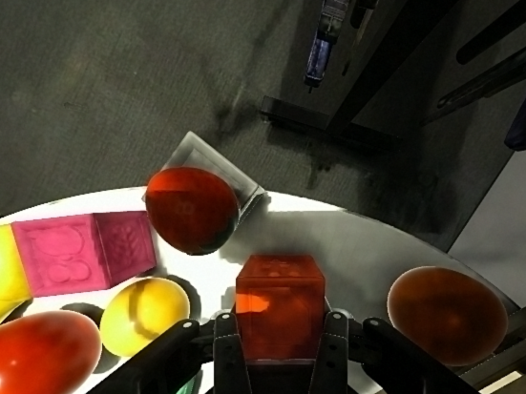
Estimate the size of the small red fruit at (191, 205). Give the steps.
Actual size ≈ 4.0 cm
Opposite edges: (171, 246), (208, 172)
Size in pixels = √((208 − 171)² + (246 − 172)²) = 83 px
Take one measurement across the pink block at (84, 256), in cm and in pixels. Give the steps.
Actual size ≈ 5.3 cm
Opposite edges: (80, 214), (89, 291)
Size in pixels = √((89 − 80)² + (291 − 214)²) = 78 px
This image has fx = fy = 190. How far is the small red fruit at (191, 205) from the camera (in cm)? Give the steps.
Distance = focal length × actual size / size in pixels = 190 × 4.0 / 83 = 9.2 cm
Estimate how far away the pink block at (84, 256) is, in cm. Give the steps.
Distance = focal length × actual size / size in pixels = 190 × 5.3 / 78 = 12.9 cm
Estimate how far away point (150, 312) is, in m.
0.141
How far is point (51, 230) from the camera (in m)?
0.127
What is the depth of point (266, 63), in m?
0.841
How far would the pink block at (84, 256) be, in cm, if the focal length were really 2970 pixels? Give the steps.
Distance = focal length × actual size / size in pixels = 2970 × 5.3 / 78 = 201.8 cm
